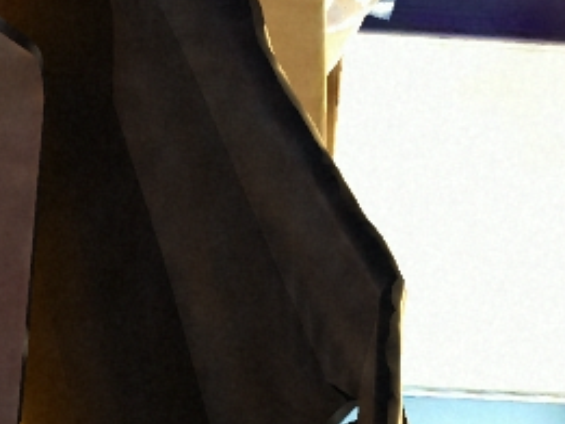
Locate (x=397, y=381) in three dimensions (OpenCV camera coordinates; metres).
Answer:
(0.016, 0.023, 0.151)

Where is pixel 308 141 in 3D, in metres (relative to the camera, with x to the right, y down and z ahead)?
(0.004, -0.011, 0.175)

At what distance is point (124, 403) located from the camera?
1.464ft

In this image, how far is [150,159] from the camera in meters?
0.36

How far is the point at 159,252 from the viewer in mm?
398

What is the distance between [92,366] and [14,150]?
3.89 inches

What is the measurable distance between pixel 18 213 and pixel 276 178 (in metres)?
0.30

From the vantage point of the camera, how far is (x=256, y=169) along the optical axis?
0.751ft

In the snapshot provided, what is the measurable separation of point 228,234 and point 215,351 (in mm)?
74

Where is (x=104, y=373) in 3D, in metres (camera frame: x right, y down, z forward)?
(-0.072, 0.065, 0.465)

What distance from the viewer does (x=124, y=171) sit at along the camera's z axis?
0.42 metres

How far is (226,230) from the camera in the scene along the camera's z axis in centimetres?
27.3

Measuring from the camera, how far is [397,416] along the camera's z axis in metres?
0.15

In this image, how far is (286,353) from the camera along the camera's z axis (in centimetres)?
24.5

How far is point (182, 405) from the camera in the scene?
39.1cm

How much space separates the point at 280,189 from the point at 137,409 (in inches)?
9.55

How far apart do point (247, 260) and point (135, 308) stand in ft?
0.58
